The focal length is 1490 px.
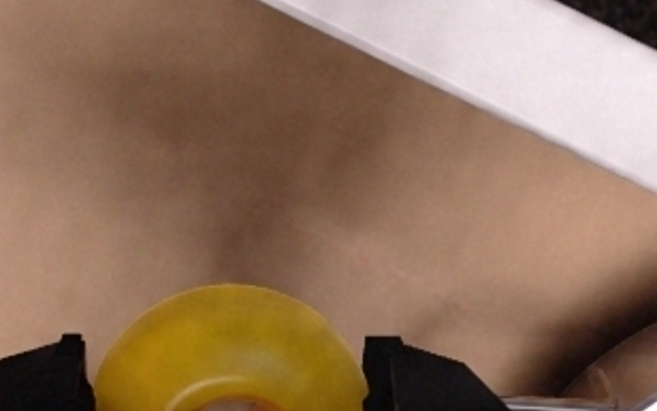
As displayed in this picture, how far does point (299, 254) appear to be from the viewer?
0.23 metres

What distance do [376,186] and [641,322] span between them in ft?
0.15

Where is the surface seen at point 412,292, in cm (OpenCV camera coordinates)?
(1.3, 1.3, 23.4)

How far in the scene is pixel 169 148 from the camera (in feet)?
0.73

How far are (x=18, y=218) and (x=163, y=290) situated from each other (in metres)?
0.03

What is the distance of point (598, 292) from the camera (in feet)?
0.78

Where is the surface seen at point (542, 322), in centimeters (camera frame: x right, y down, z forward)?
(3.3, 1.8, 23.7)

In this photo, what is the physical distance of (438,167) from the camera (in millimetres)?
229

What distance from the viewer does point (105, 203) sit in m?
0.23

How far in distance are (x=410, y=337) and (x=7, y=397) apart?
10.8 centimetres

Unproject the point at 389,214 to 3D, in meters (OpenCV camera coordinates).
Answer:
(0.009, 0.001, 0.230)

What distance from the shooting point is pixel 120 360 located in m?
0.14

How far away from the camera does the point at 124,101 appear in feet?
0.72

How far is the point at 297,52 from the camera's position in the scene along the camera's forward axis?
22.2 centimetres

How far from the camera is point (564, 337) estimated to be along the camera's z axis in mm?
238
